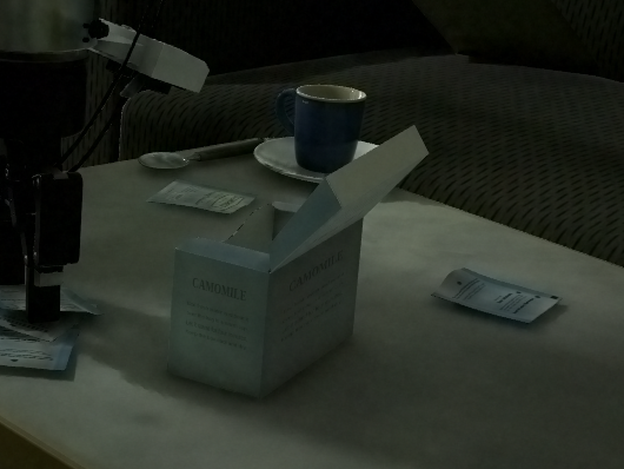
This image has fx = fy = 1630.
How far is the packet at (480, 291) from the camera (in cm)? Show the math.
Physical span ≈ 7.6 cm
Opposite edges: (444, 280), (546, 312)
Span in pixels = √((546 - 444)² + (312 - 280)²) = 107 px
Depth = focal length × physical span / span in pixels = 1630 × 7.6 / 107 = 115.8 cm
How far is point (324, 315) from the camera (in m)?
1.043
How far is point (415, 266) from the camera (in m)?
1.238
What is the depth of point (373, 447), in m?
0.934
